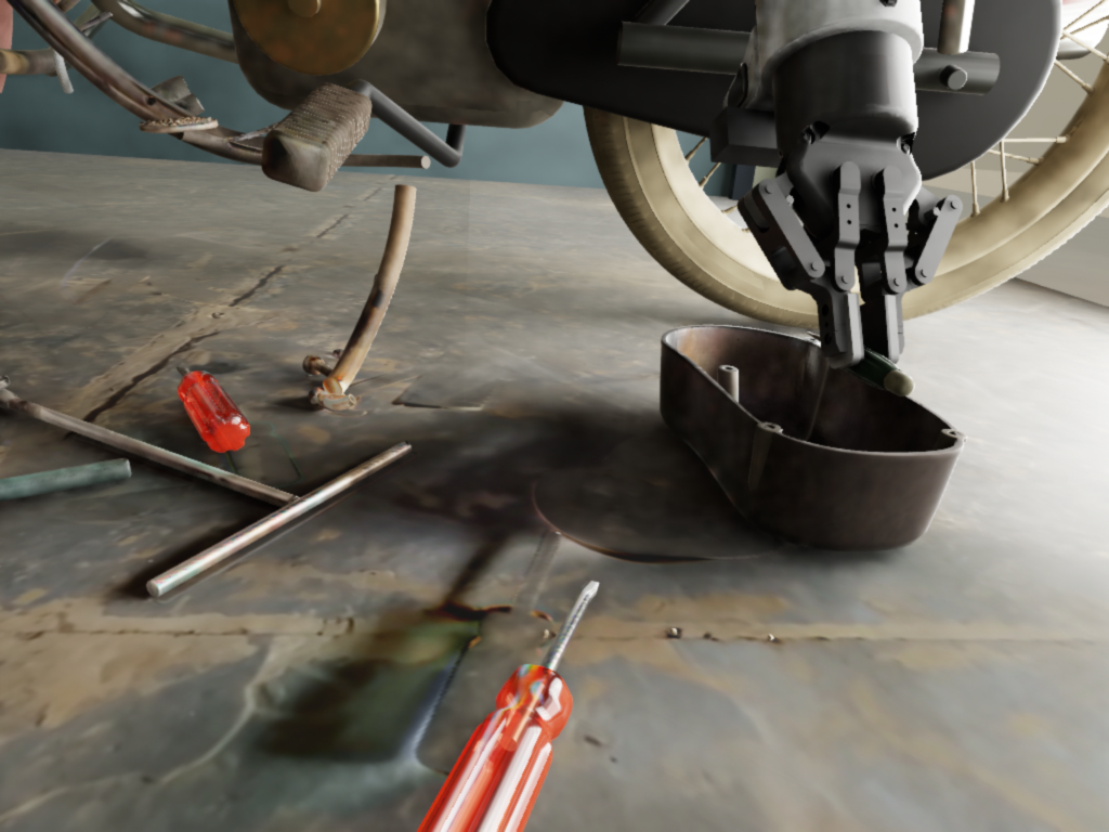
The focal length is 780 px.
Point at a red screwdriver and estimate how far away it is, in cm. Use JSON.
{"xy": [208, 394], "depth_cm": 50.6}
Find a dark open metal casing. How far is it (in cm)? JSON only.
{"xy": [775, 410], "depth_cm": 61.0}
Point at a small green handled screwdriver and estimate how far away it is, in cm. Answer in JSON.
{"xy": [895, 381], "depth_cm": 39.4}
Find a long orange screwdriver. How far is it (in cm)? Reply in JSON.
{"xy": [491, 761], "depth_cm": 24.2}
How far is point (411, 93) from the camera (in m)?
0.676
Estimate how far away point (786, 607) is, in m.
0.377
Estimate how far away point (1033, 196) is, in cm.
80.1
